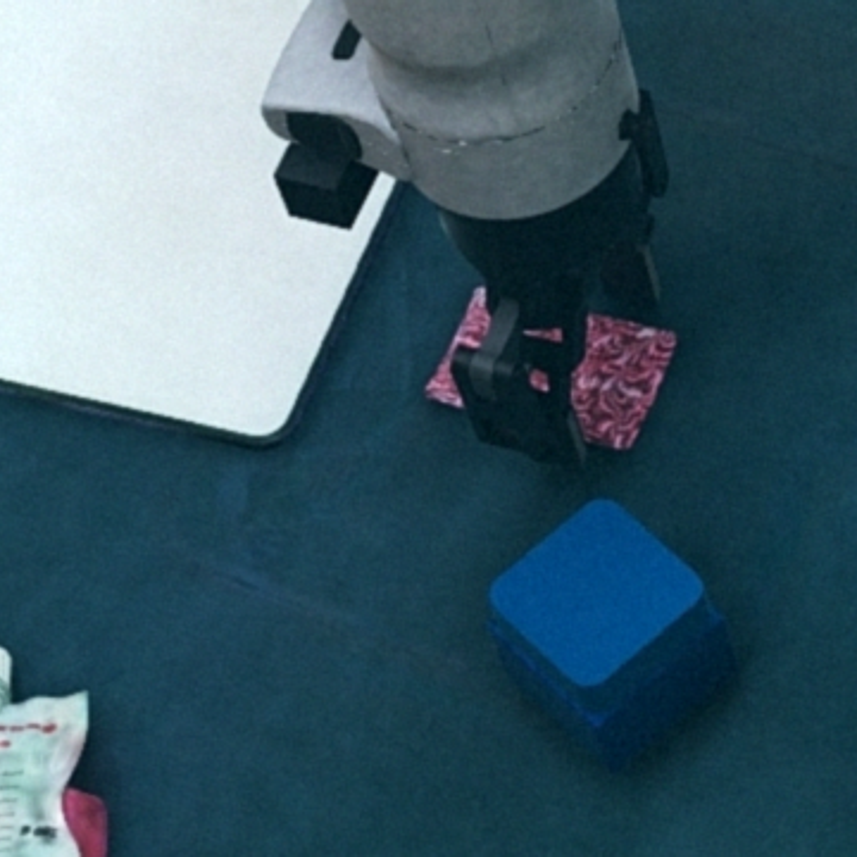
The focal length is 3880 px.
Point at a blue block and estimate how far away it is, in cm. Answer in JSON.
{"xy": [579, 589], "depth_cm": 139.3}
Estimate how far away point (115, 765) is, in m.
1.467
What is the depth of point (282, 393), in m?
1.537
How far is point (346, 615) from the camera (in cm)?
148.0
